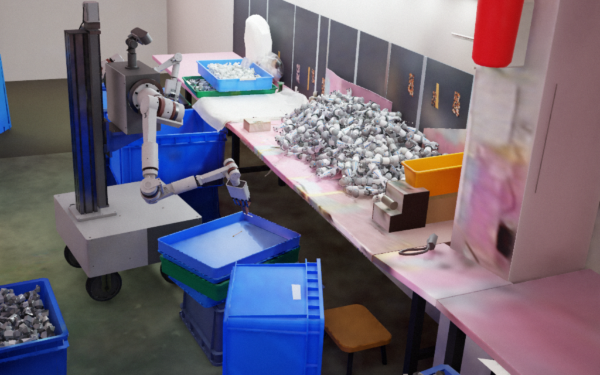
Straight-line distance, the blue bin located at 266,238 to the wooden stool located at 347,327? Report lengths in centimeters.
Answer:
55
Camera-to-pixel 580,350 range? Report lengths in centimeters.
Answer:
208
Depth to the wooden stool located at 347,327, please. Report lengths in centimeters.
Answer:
313
